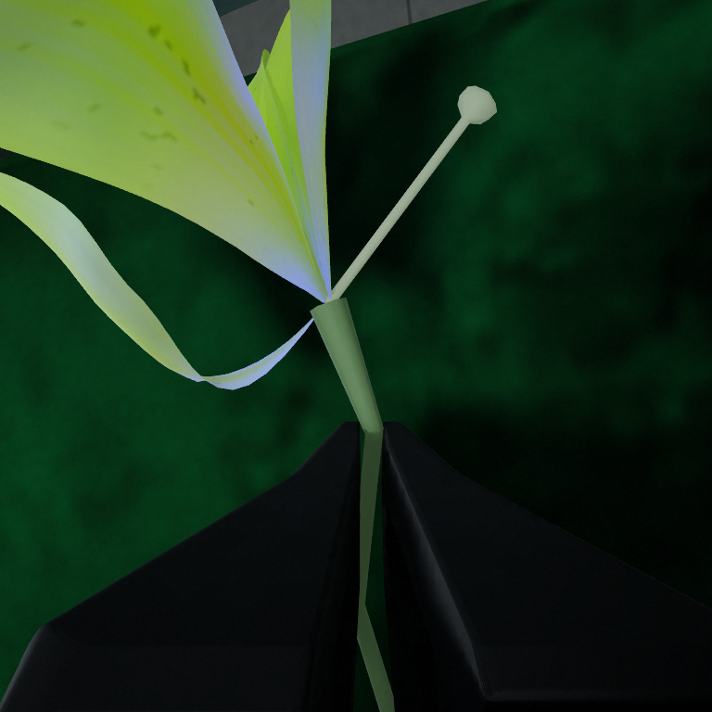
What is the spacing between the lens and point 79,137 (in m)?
0.08

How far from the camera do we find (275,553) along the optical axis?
0.06 m

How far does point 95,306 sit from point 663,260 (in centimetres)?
13.6

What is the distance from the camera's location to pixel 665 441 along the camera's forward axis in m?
0.14

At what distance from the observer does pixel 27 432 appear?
0.19 m

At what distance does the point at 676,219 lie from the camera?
0.15 meters

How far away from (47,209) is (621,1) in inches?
5.10

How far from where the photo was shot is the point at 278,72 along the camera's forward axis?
0.424 ft

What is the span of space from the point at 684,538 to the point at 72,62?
0.13 m

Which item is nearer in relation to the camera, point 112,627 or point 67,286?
point 112,627

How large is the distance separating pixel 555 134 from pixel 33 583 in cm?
16.3

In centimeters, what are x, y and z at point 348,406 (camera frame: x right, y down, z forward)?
(-0.2, 1.1, 16.5)

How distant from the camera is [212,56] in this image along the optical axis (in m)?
0.09

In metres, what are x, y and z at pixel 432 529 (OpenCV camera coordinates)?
(0.007, 0.016, 0.068)

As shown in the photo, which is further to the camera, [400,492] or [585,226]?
[585,226]

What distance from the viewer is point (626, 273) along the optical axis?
151mm

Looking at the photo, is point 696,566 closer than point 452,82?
Yes
